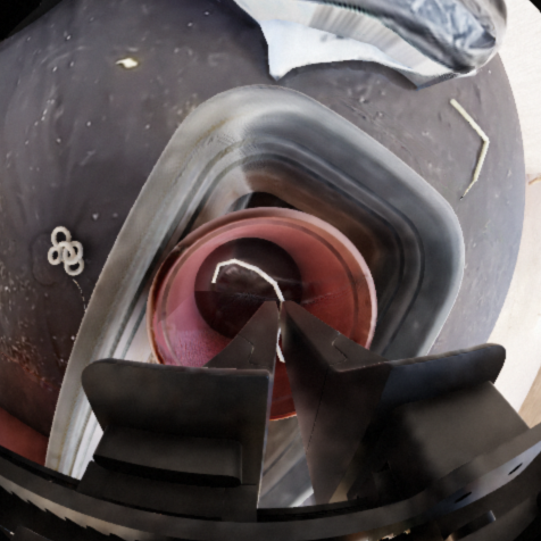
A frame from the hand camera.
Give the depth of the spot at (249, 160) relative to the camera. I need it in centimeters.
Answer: 11.9
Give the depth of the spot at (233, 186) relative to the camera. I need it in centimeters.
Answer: 14.3
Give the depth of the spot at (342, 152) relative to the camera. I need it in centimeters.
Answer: 9.9
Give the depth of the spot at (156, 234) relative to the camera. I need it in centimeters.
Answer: 9.9
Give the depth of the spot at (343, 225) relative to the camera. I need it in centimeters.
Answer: 16.9
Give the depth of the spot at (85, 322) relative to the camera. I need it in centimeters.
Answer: 9.4
